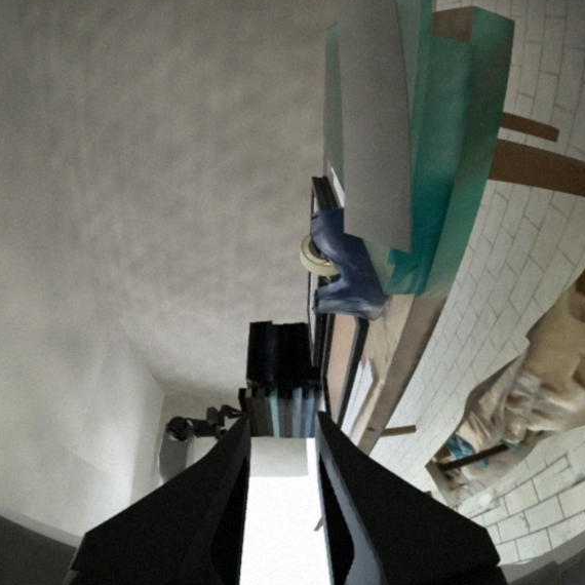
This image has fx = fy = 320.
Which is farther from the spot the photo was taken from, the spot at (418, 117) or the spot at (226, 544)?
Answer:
the spot at (418, 117)
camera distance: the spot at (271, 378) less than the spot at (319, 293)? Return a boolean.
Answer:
false
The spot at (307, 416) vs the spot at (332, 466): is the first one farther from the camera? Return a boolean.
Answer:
true
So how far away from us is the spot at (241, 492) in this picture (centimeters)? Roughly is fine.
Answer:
9 centimeters
